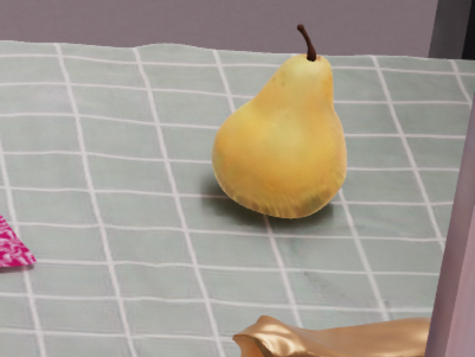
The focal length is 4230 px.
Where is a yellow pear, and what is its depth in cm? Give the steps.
Location: (284, 126)
Edge pixels: (243, 206), (332, 89)
Size in pixels = sqrt((332 - 243)**2 + (206 - 89)**2) = 147 px
Real size ~ 8.0 cm
Distance from the camera = focal length * real size / size in pixels = 4230 * 8.0 / 147 = 230.2 cm
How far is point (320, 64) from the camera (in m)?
2.305
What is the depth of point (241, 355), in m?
2.103
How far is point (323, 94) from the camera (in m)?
2.306
